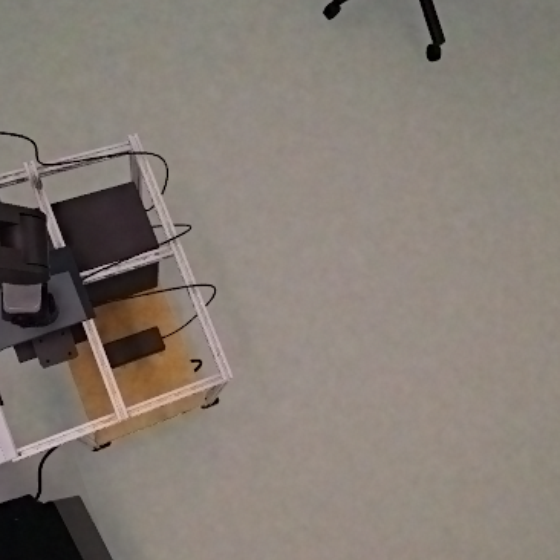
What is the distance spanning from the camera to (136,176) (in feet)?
5.047

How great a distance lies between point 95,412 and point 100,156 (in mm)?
611

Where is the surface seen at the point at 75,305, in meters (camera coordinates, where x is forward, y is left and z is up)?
(1.241, 0.382, -0.051)

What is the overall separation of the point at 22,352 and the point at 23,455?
0.189 metres

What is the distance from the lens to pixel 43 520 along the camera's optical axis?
46.97 inches

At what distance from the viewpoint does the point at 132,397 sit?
5.230ft

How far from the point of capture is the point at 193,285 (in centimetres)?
128.8

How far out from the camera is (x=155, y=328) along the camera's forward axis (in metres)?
1.618

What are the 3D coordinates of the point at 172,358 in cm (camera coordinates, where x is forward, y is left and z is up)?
(164.0, 27.0, -20.1)

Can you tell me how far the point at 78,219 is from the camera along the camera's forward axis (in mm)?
1389

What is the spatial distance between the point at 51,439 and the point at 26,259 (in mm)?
463

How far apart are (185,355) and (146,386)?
0.404 feet

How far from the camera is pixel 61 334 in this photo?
1242 mm

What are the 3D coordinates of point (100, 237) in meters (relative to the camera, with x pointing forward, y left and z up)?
(1.387, 0.373, 0.083)

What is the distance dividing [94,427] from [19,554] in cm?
26.0

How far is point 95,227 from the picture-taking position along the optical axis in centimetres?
139.1

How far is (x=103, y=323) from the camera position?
1.634 metres
